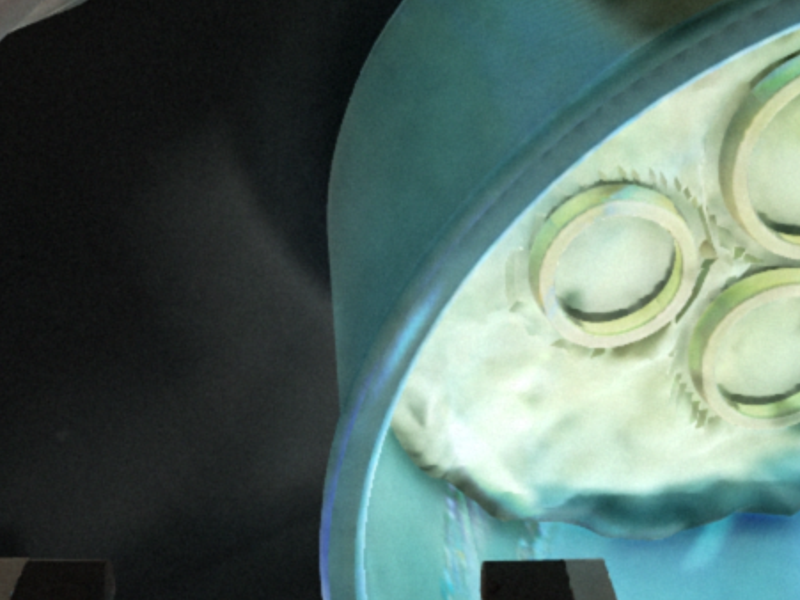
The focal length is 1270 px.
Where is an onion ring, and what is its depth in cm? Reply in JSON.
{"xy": [715, 313], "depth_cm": 24.7}
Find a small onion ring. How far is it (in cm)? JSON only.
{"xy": [552, 251], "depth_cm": 23.2}
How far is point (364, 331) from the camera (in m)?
0.18
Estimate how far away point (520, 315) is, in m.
0.24
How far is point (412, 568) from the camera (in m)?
0.22
